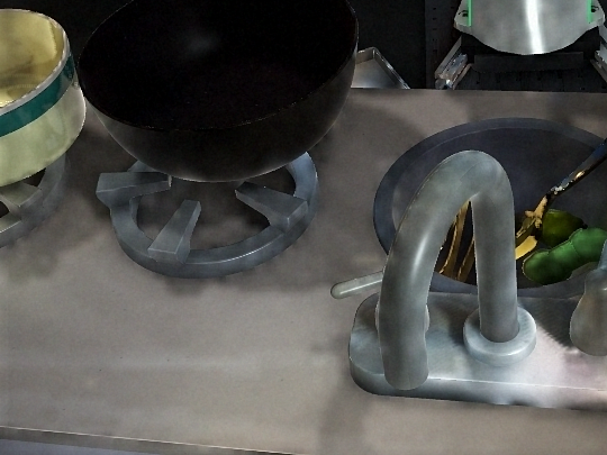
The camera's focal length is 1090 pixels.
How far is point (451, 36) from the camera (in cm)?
144.6
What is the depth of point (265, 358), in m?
0.590
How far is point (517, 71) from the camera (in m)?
1.371
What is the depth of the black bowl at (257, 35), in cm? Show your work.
True span ~ 16.8 cm
Edge pixels: (77, 75), (352, 75)
Apparent span = 352 - 77 = 275 px
Depth = focal length * true span / apparent span = 1090 * 16.8 / 275 = 66.6 cm
